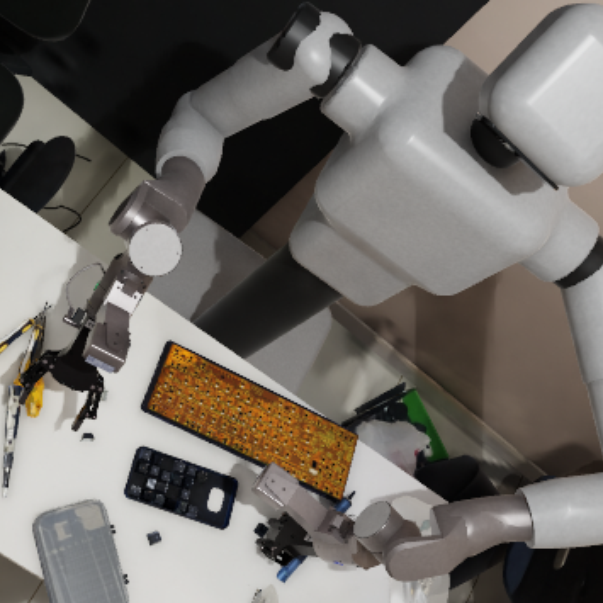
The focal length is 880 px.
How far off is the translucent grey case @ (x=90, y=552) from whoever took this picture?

120 cm.

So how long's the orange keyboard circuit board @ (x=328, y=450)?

34 cm.

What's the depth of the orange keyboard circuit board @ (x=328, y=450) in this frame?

141 cm.

